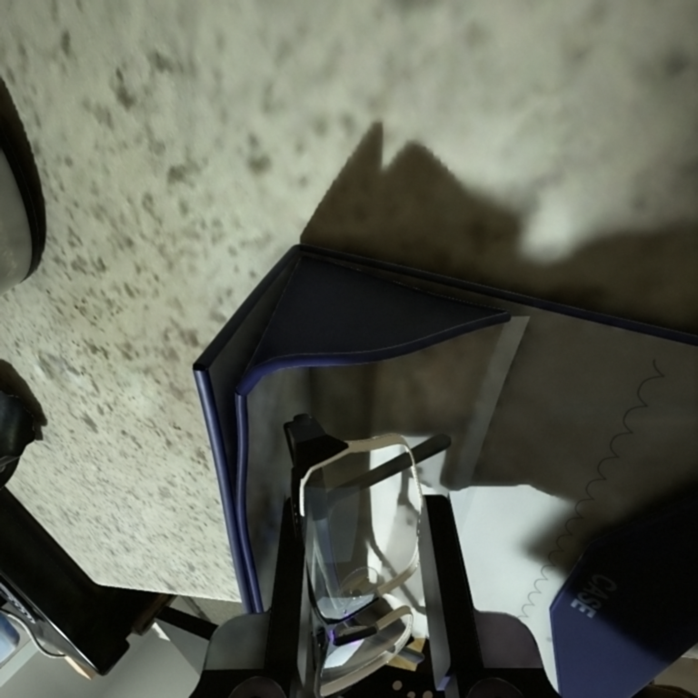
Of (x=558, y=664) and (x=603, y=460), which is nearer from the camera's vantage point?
(x=603, y=460)

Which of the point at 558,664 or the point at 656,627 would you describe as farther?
the point at 558,664

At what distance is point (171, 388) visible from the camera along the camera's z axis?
0.19 metres

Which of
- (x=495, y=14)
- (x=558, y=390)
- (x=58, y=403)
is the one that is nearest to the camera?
(x=495, y=14)

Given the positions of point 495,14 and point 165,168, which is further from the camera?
point 165,168

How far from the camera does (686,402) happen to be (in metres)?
0.09

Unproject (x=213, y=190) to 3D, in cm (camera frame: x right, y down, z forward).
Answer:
(-4.0, -4.7, 12.1)

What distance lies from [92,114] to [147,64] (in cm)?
3.2

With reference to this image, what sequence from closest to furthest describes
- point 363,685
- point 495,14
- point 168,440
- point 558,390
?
1. point 495,14
2. point 558,390
3. point 168,440
4. point 363,685

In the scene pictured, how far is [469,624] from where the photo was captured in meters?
0.09

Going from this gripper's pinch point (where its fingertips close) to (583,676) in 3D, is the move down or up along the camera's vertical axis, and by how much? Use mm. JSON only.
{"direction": "down", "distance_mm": 64}

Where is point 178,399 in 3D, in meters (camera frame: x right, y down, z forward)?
(-0.079, 0.023, 0.191)

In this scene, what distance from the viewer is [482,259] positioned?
0.09 m

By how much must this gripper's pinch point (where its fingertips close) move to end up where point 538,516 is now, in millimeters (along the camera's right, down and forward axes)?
(49, 2, 3)

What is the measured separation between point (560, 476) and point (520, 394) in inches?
1.04

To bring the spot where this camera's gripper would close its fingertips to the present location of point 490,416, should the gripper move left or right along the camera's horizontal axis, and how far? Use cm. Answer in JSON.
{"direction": "right", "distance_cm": 3.1}

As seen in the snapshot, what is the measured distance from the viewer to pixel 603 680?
134 mm

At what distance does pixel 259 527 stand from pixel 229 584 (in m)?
0.22

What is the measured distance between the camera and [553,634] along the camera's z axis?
0.446 ft

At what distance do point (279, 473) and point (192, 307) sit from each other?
0.07m

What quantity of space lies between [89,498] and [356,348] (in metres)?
0.36

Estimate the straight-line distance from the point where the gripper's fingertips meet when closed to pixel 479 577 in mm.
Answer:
60

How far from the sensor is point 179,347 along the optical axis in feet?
0.56

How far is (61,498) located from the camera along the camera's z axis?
38.4 cm

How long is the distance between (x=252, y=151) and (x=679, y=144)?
0.301ft

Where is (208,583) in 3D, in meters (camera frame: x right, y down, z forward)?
(-0.101, 0.169, 0.299)

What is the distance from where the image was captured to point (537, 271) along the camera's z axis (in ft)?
0.29
